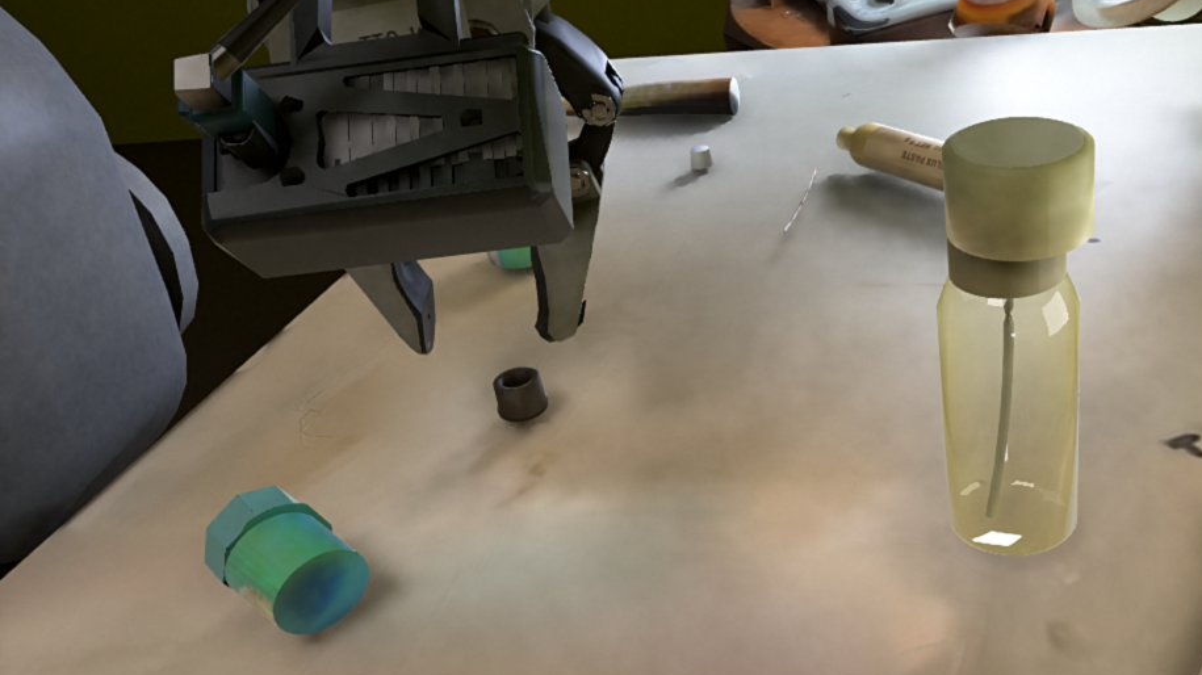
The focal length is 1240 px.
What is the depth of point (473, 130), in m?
0.227
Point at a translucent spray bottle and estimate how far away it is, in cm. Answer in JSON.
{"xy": [1005, 342], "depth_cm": 26.3}
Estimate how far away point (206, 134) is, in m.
0.231
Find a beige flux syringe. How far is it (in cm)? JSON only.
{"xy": [880, 150], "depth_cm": 49.0}
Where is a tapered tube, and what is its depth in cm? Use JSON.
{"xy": [717, 101], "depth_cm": 59.0}
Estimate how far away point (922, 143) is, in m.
0.477
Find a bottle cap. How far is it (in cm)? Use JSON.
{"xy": [1030, 206], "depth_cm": 24.6}
